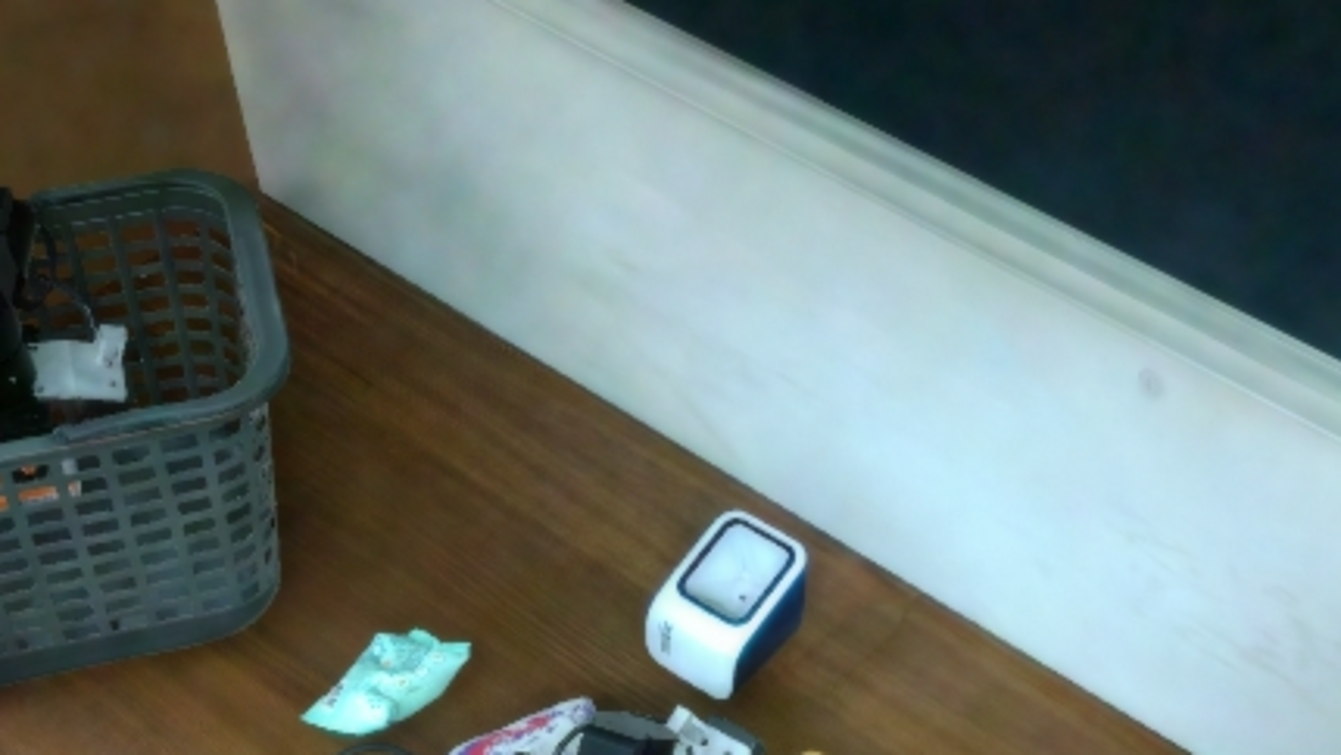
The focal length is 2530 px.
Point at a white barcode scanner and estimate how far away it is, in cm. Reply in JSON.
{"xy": [725, 641], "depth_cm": 195.0}
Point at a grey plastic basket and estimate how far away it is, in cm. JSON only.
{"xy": [14, 606], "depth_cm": 203.3}
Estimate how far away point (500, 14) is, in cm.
200.9
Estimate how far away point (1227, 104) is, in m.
1.593
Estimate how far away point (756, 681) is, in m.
1.997
